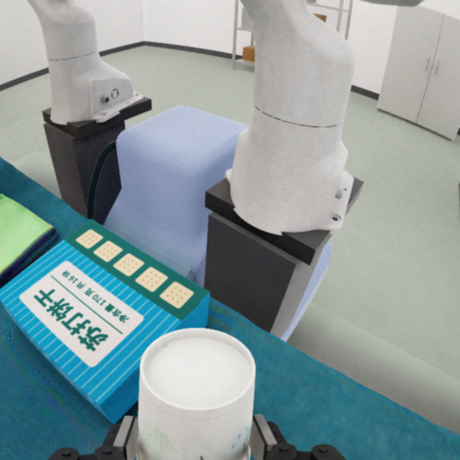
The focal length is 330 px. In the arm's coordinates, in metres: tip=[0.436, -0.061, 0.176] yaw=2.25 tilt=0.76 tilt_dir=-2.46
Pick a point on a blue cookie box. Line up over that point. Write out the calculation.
Blue cookie box: pixel (94, 274)
Spot straight below the gripper: (191, 452)
Error right in the picture ≈ -0.090 m
Error up in the picture ≈ 0.148 m
Picture right, in the arm's axes = (cos(yaw), sin(yaw)) = (cos(2.25), sin(2.25)) = (-0.628, 0.778)
Picture up, in the arm's axes = (-sin(yaw), cos(yaw)) = (-0.778, -0.628)
Move = error right * picture right + error up * picture up = -0.090 * (-0.628, 0.778) + 0.148 * (-0.778, -0.628) = (-0.059, -0.163) m
Goal = tip + move = (0.436, -0.061) + (-0.059, -0.163) = (0.377, -0.224) m
Distance to move = sqrt((-0.059)^2 + (-0.163)^2) = 0.173 m
Lined up already (within 0.02 m)? 0.173 >= 0.02, so no
